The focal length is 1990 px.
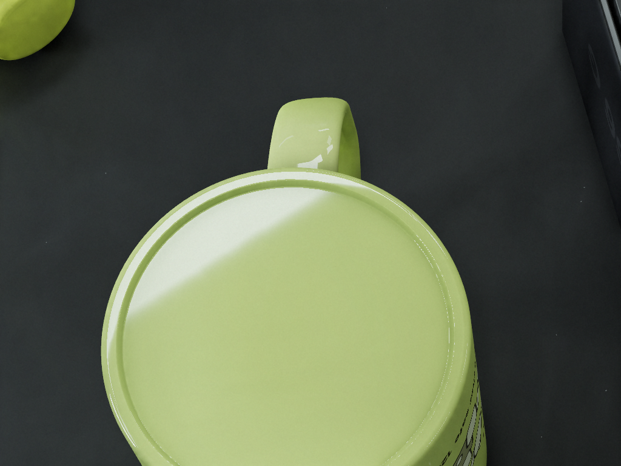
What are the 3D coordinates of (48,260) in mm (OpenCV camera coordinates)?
(-74, 8, 560)

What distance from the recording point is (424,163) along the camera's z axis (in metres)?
0.559

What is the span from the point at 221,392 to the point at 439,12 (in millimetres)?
180

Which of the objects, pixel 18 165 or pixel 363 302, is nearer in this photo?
pixel 363 302

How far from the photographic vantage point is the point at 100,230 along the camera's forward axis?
0.562m

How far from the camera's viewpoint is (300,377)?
1.439 feet

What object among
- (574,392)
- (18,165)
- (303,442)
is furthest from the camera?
(18,165)

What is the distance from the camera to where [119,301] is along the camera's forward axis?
0.449m

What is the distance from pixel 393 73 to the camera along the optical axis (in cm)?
57.1

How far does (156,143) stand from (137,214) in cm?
2.3

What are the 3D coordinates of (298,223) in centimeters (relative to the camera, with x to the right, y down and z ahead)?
(-0.3, -0.2, 45.3)

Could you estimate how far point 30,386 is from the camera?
0.546 meters

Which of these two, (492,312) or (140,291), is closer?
(140,291)

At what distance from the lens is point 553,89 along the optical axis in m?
0.564

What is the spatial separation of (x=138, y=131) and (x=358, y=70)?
0.216 feet

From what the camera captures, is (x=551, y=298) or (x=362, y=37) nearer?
(x=551, y=298)

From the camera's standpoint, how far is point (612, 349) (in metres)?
0.532

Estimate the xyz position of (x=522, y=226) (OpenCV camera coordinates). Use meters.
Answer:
(0.059, -0.002, 0.549)

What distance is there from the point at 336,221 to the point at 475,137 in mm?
118

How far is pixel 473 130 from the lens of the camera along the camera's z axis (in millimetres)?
562

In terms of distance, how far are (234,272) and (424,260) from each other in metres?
0.043

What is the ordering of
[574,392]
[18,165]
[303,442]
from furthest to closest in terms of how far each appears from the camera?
[18,165], [574,392], [303,442]

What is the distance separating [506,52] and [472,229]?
0.183 ft
